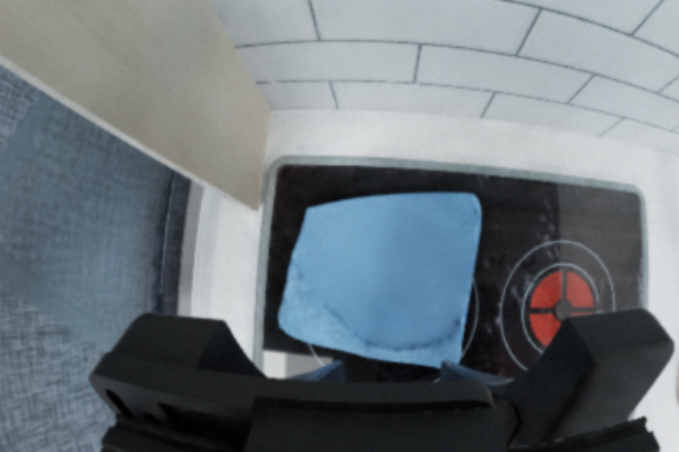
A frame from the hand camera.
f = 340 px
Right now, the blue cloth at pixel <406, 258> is 65 millimeters from the gripper tips.
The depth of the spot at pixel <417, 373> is 192 millimeters.
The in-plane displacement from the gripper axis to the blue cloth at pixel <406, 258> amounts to 8 millimeters right and 24 millimeters up.
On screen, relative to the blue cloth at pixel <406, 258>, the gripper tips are lower.
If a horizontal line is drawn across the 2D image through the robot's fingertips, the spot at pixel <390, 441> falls below it.
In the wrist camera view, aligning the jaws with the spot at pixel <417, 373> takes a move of 16 millimeters right and 36 millimeters down.
